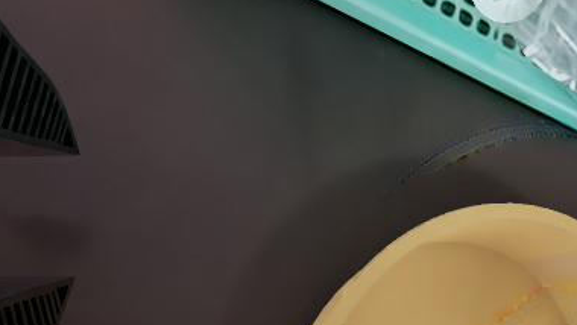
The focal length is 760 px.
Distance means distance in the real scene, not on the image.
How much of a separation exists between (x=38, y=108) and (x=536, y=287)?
0.284m

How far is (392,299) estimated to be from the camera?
349 millimetres

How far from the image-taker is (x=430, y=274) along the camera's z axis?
0.356 metres

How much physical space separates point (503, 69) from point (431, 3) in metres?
0.048

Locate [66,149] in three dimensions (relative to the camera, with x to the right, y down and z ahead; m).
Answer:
(-0.050, -0.003, 0.176)

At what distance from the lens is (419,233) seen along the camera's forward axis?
0.982ft

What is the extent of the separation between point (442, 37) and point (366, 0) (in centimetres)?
4.1

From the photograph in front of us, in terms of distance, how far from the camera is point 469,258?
14.28 inches

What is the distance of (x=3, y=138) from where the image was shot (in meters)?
0.153

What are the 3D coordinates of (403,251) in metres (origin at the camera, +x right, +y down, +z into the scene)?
(0.045, 0.035, 0.296)

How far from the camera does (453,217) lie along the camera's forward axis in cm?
30.4

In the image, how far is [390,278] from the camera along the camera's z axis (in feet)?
1.145

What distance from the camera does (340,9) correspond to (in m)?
0.341

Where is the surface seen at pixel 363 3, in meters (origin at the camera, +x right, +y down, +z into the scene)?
(0.034, -0.071, 0.337)

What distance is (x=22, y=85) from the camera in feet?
0.518

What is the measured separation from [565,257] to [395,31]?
133mm
